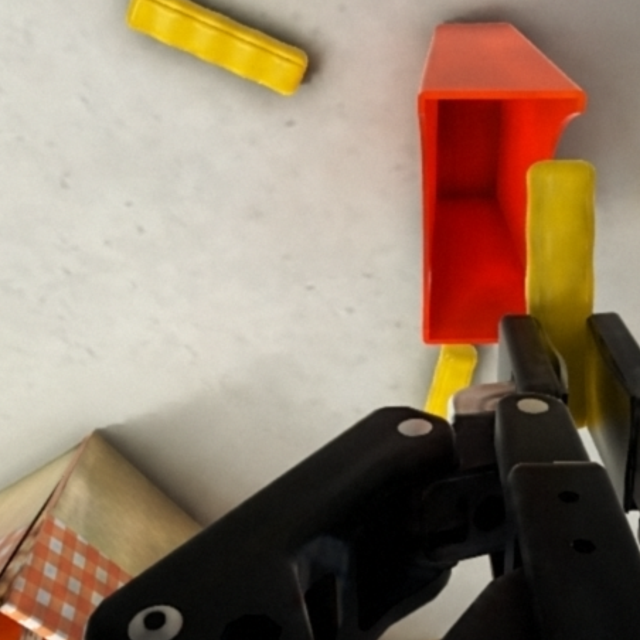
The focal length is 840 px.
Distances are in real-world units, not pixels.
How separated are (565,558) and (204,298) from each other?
0.783ft

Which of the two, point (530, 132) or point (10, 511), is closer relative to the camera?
point (530, 132)

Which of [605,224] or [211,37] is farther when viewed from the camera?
[605,224]

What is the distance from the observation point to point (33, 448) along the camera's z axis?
367mm

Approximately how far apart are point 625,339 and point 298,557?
0.082 metres

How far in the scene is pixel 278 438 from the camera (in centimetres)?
35.5

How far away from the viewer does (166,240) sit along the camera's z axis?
29.8 cm

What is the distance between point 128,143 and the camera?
27.7 cm

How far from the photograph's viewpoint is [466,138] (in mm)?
264

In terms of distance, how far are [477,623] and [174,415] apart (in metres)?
0.273

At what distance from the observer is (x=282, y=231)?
29.3cm

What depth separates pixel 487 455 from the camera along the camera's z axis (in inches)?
4.89

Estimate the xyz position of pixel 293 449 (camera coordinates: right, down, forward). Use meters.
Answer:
(-0.011, 0.055, 0.358)

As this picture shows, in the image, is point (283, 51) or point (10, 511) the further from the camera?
point (10, 511)

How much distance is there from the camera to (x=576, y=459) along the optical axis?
110 mm

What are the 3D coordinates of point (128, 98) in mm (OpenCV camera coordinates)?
(-60, -70, 267)

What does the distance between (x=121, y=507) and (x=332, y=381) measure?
0.323 ft

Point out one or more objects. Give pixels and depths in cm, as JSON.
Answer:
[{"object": "yellow toy fry", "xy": [554, 186], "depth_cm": 15.9}]
